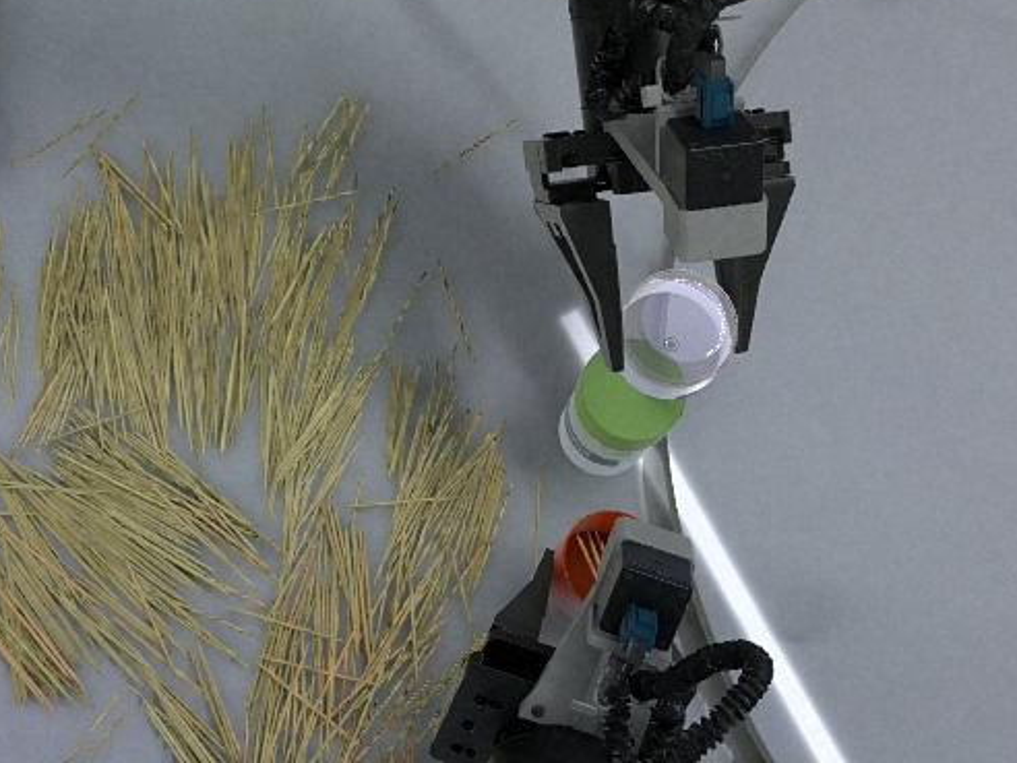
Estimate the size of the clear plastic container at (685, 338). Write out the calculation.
Physical size ≈ 5.6 cm
Opposite edges: (677, 398), (681, 268)
Size in pixels = √((681 - 677)² + (398 - 268)²) = 130 px
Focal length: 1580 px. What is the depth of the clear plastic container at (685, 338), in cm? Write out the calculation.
Depth = focal length · physical size / size in pixels = 1580 · 5.6 / 130 = 68.1 cm
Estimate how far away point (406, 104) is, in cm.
84.5
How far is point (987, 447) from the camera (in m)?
0.81
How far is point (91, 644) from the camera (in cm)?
73.2
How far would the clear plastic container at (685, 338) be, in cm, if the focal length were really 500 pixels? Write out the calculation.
Depth = focal length · physical size / size in pixels = 500 · 5.6 / 130 = 21.5 cm
